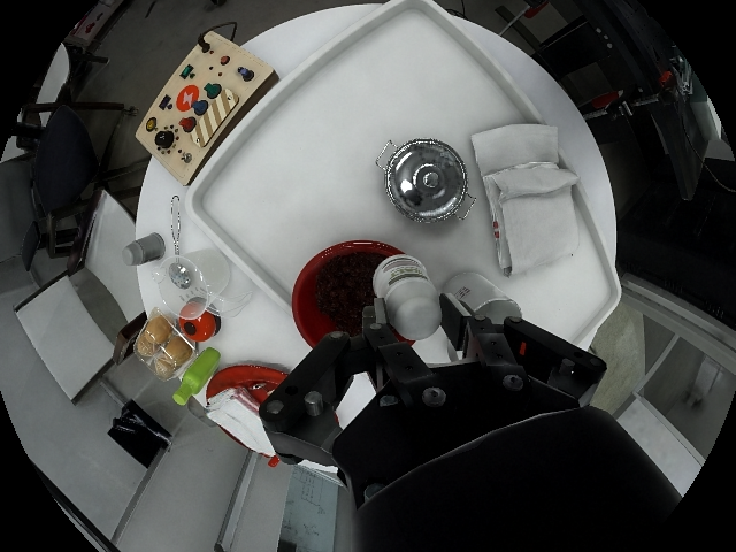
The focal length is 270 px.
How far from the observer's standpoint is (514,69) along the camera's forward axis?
26.9cm

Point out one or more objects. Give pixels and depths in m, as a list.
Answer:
- white furniture (100, 252): 0.659 m
- pot lid (435, 189): 0.277 m
- dark chair (87, 174): 0.511 m
- folded white cloth (529, 205): 0.306 m
- small white container (406, 304): 0.145 m

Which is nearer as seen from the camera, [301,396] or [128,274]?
[301,396]

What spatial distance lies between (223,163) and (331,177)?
5.77 inches

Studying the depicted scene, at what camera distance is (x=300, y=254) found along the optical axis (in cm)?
34.2

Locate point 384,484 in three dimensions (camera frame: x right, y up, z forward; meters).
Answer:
(0.004, -0.052, 0.051)

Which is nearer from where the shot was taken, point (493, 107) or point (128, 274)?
point (493, 107)

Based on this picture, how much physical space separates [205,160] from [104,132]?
157.4 cm

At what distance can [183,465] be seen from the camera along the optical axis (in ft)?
2.289

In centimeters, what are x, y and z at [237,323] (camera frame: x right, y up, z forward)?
(-20.3, -7.4, 37.4)

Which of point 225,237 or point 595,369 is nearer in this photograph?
point 595,369

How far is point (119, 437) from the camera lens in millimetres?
530

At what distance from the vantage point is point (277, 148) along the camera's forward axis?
299 mm

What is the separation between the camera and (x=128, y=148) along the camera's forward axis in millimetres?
877

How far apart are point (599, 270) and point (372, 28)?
1.786 feet

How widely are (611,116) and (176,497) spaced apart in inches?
61.63

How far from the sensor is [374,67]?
0.269m

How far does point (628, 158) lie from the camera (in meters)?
0.955
